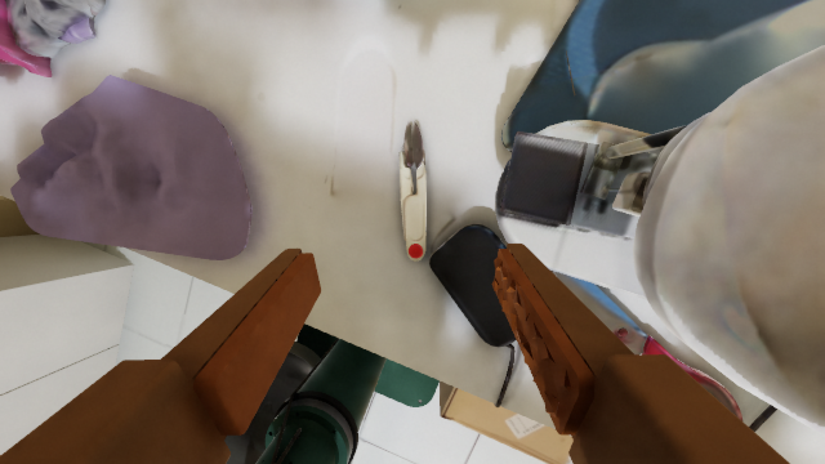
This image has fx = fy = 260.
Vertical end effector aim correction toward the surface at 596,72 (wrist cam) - Up
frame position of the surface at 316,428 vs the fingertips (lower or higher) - Lower
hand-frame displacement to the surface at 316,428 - Left: 14 cm, then down: 39 cm, then forward: 17 cm
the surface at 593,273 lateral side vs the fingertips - Right
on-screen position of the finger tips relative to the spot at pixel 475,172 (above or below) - Below
